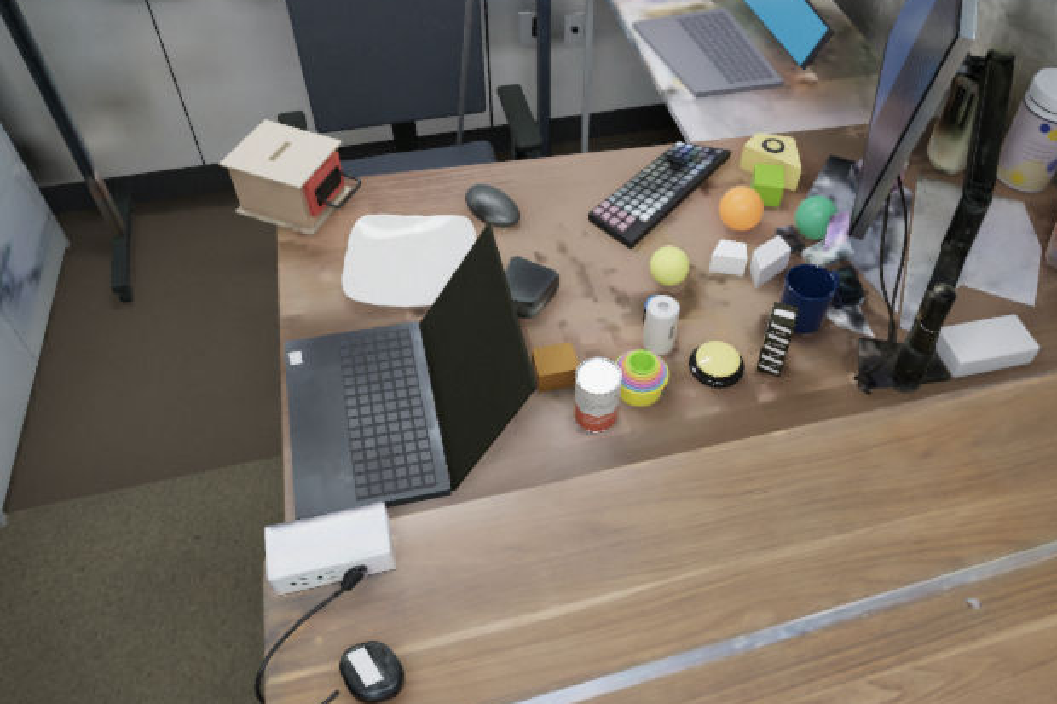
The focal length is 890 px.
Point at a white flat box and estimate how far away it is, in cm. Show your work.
Pixel: (974, 338)
Opposite edges: (937, 354), (1031, 336)
Size in pixels = √((1031 − 937)² + (354 − 336)²) = 96 px
Physical size ≈ 15.0 cm
Distance from the camera = focal length × physical size ÷ size in pixels = 890 × 15.0 ÷ 96 = 139.1 cm
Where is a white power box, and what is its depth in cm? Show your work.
Pixel: (290, 570)
Opposite edges: (266, 562), (391, 536)
Size in pixels = √((391 − 266)² + (562 − 536)²) = 128 px
Physical size ≈ 14.4 cm
Distance from the camera = focal length × physical size ÷ size in pixels = 890 × 14.4 ÷ 128 = 100.1 cm
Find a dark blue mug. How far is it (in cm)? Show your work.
Pixel: (814, 294)
Opposite edges: (782, 288), (828, 307)
Size in pixels = √((828 − 782)² + (307 − 288)²) = 50 px
Physical size ≈ 7.7 cm
Distance from the camera = focal length × physical size ÷ size in pixels = 890 × 7.7 ÷ 50 = 137.1 cm
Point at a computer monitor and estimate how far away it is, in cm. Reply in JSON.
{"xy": [912, 80], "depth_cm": 135.3}
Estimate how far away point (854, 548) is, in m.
1.143
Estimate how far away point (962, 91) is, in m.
1.621
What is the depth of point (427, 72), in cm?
212.9
